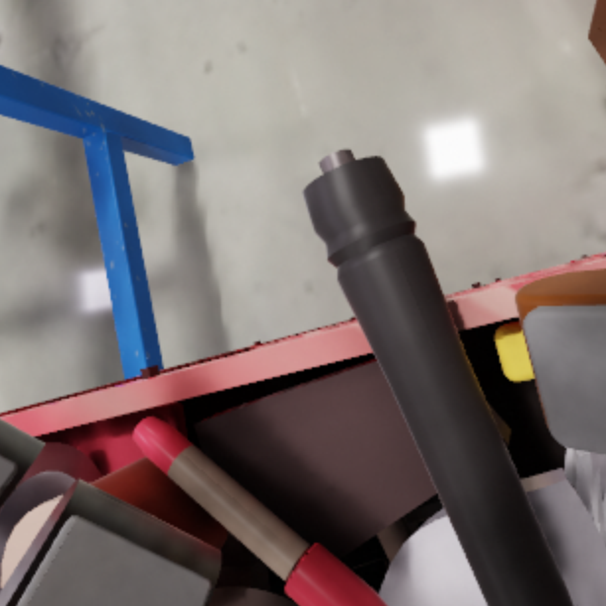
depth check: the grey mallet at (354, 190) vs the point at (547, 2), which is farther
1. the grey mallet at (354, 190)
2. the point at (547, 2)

2

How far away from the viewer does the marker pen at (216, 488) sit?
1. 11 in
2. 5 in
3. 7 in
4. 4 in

3

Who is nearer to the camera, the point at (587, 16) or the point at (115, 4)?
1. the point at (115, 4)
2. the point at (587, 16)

2

